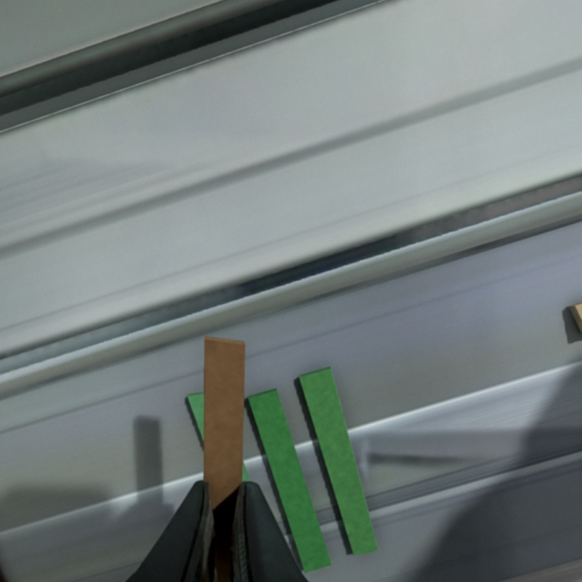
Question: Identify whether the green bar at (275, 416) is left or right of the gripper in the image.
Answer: right

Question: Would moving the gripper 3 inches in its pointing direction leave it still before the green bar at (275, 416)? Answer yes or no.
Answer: no

